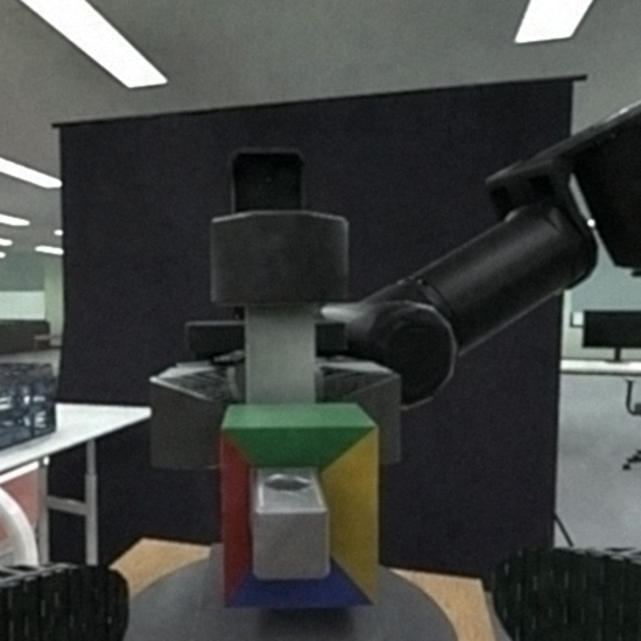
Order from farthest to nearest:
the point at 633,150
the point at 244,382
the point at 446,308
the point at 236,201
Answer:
the point at 633,150, the point at 446,308, the point at 236,201, the point at 244,382

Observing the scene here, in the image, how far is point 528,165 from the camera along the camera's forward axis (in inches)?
18.50

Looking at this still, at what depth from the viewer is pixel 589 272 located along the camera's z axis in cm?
46.8

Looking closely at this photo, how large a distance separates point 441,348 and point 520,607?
0.316m

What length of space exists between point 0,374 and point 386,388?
1747 millimetres

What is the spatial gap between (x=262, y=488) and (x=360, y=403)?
0.204 feet

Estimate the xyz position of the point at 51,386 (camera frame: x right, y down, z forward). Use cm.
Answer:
(-95.6, 23.8, 183.2)

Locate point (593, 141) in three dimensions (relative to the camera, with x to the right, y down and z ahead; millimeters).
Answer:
(205, -134, 442)

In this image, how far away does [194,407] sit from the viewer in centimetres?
14.5

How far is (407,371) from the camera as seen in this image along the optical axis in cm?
37.4

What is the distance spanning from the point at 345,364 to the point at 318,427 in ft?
0.322

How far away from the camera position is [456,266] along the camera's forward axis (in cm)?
43.0

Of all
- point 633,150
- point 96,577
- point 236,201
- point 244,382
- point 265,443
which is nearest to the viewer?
point 96,577

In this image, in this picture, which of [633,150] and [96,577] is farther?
[633,150]

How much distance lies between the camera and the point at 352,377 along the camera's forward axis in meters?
0.171

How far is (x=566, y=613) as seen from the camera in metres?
0.066

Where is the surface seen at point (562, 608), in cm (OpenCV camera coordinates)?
(2.9, 3.5, 6.7)

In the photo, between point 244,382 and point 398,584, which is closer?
point 398,584

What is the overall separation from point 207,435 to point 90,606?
3.08 inches

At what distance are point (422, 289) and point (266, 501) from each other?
34.3 centimetres

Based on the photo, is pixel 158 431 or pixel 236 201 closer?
pixel 158 431

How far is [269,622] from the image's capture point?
10.9 cm

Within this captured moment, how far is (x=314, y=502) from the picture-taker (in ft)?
0.282
